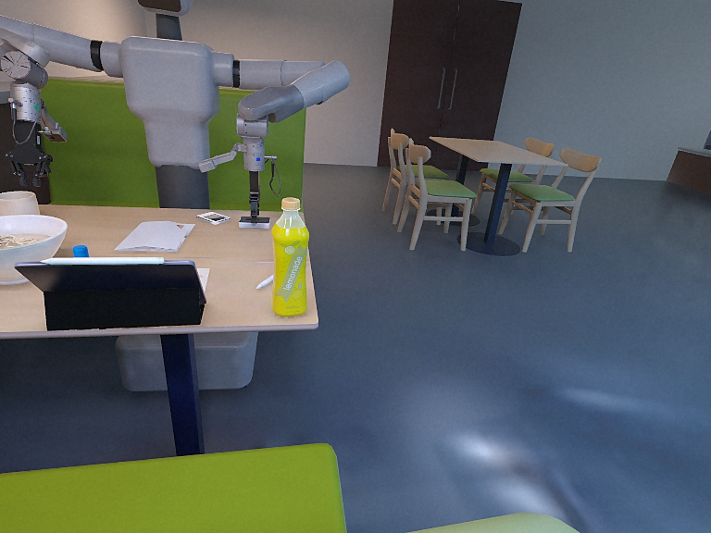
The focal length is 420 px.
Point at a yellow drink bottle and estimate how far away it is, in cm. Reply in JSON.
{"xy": [290, 289], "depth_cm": 77.8}
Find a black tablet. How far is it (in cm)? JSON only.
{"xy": [86, 285], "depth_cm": 69.4}
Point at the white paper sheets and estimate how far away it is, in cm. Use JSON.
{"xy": [149, 233], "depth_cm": 110.2}
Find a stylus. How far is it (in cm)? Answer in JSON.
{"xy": [86, 262], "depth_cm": 62.7}
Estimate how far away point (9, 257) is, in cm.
76.5
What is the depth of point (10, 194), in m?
1.11
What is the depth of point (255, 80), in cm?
130.6
